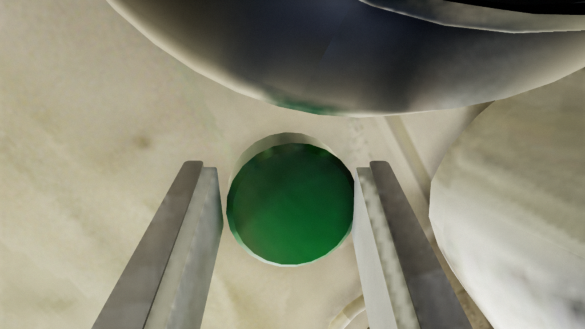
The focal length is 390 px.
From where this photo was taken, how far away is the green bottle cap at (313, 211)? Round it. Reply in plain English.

The depth of the green bottle cap at (313, 211) is 9cm.

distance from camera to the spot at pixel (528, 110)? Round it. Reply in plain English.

The camera sees the spot at pixel (528, 110) at a depth of 11cm.

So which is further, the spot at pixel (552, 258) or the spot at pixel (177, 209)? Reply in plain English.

From the camera's viewpoint, the farther of the spot at pixel (552, 258) and the spot at pixel (177, 209) is the spot at pixel (552, 258).

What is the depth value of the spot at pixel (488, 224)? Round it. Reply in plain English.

The camera sees the spot at pixel (488, 224) at a depth of 11cm.

